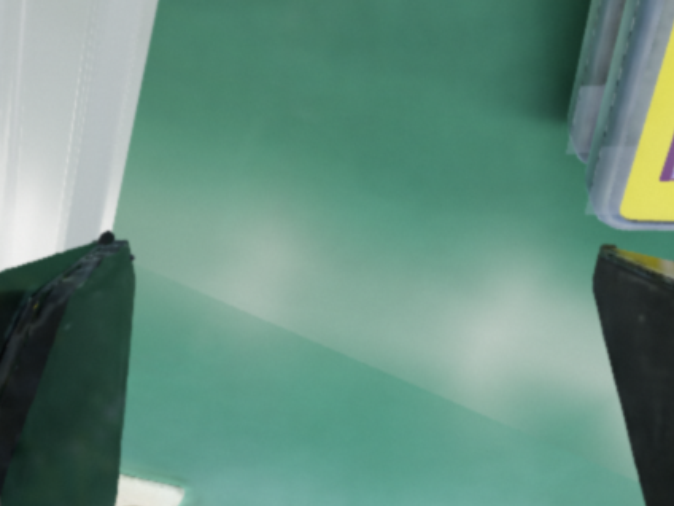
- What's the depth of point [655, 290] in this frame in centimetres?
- 8.8 cm
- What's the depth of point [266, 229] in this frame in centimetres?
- 16.3 cm
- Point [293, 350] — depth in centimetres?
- 19.2 cm
